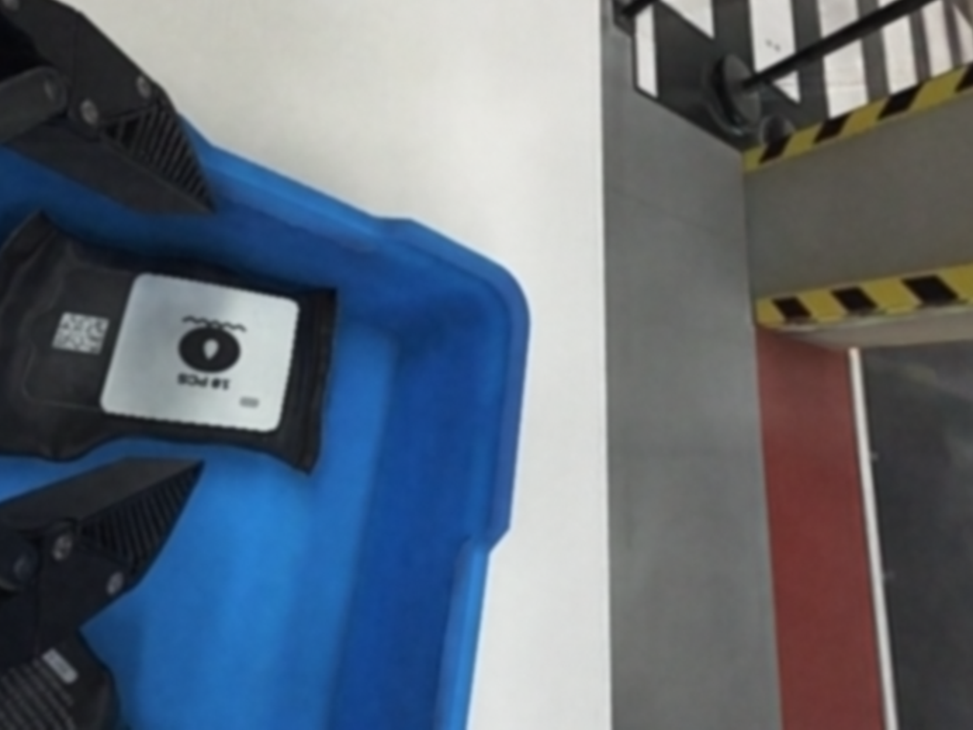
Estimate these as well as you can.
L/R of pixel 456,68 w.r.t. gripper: Right.
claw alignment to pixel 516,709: Right by 13 cm and down by 21 cm.
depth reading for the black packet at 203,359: 21 cm.
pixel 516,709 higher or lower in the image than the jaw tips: Lower.
